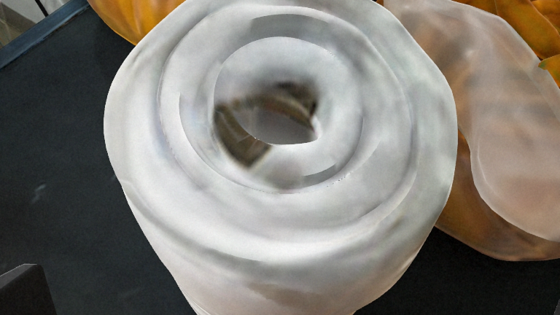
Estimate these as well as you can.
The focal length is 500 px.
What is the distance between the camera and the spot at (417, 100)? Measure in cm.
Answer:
About 12.2 cm
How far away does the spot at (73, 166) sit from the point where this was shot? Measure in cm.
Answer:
About 29.7 cm
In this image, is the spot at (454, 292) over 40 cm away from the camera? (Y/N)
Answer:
N
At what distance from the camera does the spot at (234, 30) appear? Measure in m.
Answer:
About 0.128 m
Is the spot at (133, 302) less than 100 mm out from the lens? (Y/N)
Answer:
N
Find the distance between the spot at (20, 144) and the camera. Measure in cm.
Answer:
About 30.4 cm
